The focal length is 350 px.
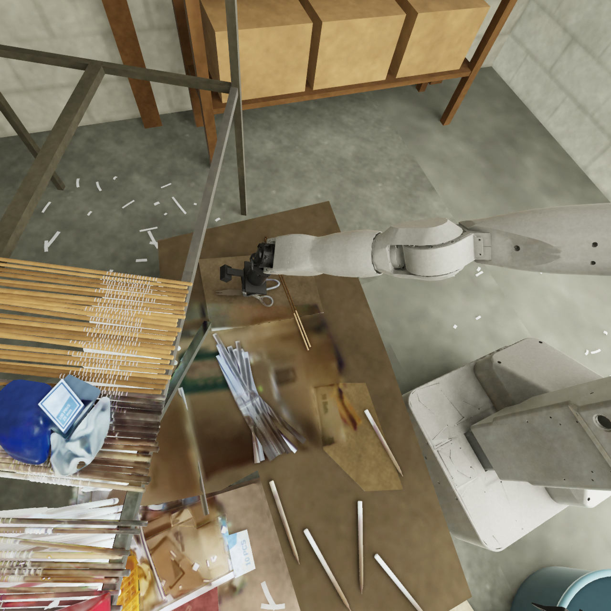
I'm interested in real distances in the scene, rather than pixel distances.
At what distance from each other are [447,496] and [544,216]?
0.922 meters

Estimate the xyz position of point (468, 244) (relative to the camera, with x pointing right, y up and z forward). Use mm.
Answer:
(303, 113, 659)

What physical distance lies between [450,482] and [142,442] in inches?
35.29

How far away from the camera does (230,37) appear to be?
1.008 metres

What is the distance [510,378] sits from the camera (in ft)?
3.608

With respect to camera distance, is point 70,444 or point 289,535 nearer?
point 70,444

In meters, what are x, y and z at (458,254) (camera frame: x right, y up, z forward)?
(0.282, 0.094, 0.652)

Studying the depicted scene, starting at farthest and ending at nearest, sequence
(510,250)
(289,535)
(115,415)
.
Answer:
(289,535) > (115,415) > (510,250)

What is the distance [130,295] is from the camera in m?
0.799

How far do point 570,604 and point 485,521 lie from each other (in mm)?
301

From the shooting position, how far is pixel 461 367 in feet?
4.064

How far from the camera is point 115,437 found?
2.206ft

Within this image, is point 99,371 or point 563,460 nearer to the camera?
point 99,371

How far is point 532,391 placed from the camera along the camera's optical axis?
105.2 centimetres

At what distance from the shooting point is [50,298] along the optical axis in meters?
0.774

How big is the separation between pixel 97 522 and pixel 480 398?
44.23 inches

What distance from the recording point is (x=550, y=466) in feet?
2.721
